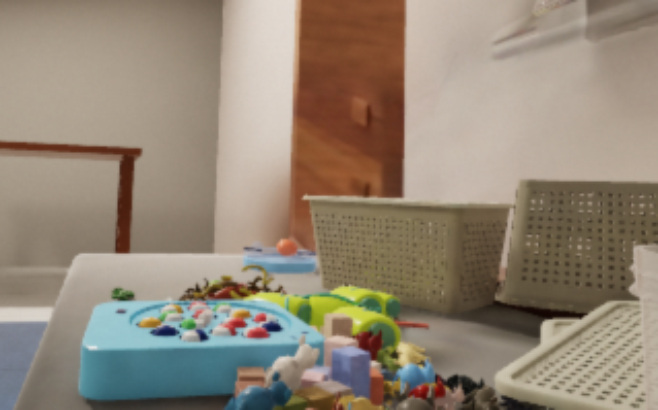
| the open beige basket near x=399, y=231 camera range | 0.78 m |
| distance camera to the surface at x=514, y=268 | 0.69 m |
| camera range to the surface at x=463, y=268 | 0.75 m |
| more distant: the surface at x=372, y=378 or the surface at x=494, y=227 | the surface at x=494, y=227 |
| range to the surface at x=425, y=305 | 0.77 m |
